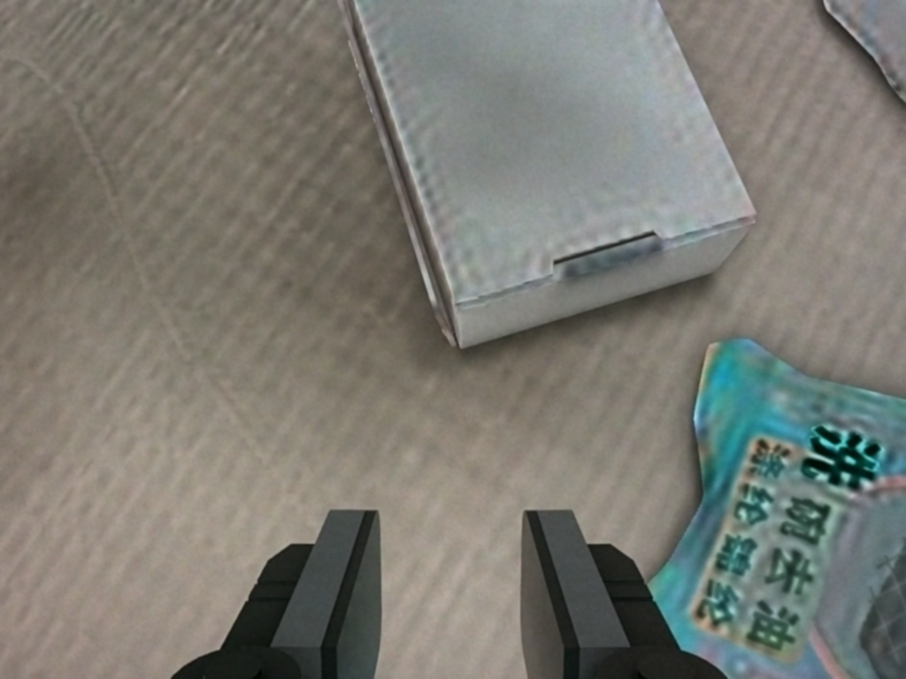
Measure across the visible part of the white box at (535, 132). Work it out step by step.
True span ≈ 10.3 cm
Opposite edges: (392, 178), (696, 82)
Span in pixels = √((696 - 392)² + (178 - 82)²) = 319 px
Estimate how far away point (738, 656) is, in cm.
20.9
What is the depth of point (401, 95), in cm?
24.0
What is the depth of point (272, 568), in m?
0.102
